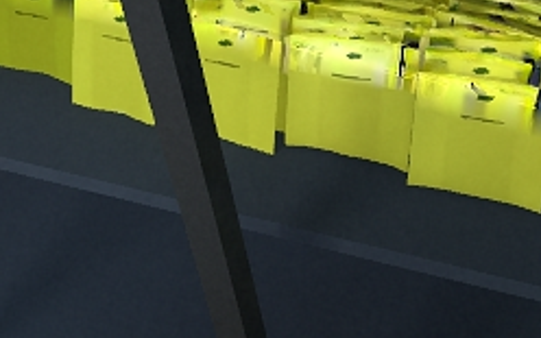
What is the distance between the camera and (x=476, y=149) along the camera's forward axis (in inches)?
56.48

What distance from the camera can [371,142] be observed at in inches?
59.76

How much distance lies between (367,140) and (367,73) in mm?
91

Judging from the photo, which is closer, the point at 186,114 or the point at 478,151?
the point at 186,114

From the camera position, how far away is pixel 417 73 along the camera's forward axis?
1.455m

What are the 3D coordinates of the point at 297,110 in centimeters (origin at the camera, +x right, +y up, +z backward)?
(3.5, 7.6, -154.2)

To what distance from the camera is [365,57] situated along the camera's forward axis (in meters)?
1.478

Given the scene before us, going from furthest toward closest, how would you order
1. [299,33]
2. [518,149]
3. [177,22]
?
1. [299,33]
2. [518,149]
3. [177,22]

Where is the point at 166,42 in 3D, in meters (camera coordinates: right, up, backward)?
(-0.095, 0.117, -1.104)

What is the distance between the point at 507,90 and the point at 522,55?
0.176 ft

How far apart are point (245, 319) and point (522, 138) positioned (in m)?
0.391

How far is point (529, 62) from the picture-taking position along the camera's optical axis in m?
1.419

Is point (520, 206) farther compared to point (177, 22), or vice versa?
point (520, 206)

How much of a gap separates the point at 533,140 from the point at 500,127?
4.2 centimetres

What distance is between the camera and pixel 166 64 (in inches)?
44.39

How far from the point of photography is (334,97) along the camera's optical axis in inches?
59.47

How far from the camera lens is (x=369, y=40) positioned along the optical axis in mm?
1480

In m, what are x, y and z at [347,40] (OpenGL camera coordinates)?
(0.096, 0.160, -1.483)

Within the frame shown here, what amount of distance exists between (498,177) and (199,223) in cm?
38.2

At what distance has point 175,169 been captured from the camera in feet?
4.086

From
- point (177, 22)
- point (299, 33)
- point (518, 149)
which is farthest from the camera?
point (299, 33)

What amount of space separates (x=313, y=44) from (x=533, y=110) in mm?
292
